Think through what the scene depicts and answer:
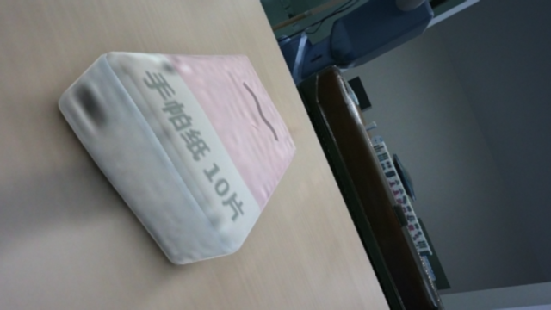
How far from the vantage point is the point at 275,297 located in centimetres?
10.0

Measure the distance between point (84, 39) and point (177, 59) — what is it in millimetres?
29

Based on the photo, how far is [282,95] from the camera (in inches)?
8.79

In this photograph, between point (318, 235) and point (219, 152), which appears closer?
point (219, 152)

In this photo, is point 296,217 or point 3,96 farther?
point 296,217

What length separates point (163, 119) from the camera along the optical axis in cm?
5.2

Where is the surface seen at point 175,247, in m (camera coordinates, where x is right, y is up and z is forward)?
(-0.025, -0.023, 0.061)

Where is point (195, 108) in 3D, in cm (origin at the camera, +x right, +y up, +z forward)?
(-2.1, 1.2, 6.2)

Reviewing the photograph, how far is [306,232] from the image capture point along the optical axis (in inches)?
6.00

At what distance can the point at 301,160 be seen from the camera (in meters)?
0.199

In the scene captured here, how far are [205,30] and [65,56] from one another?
88 millimetres

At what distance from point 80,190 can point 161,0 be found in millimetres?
96

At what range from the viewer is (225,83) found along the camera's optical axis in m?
0.081

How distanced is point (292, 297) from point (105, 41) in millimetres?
124

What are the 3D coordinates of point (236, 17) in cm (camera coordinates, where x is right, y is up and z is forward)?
(-3.1, 11.0, 19.0)

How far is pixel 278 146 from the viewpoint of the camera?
10.0 centimetres

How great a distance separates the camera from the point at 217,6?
16.5 cm

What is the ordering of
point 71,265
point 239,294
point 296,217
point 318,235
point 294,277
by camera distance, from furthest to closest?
point 318,235
point 296,217
point 294,277
point 239,294
point 71,265

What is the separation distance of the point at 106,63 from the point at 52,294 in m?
0.045

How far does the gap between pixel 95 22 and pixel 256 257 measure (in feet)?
0.325

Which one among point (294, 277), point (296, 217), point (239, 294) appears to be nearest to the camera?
point (239, 294)

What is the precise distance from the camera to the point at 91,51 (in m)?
0.069

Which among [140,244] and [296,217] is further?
[296,217]
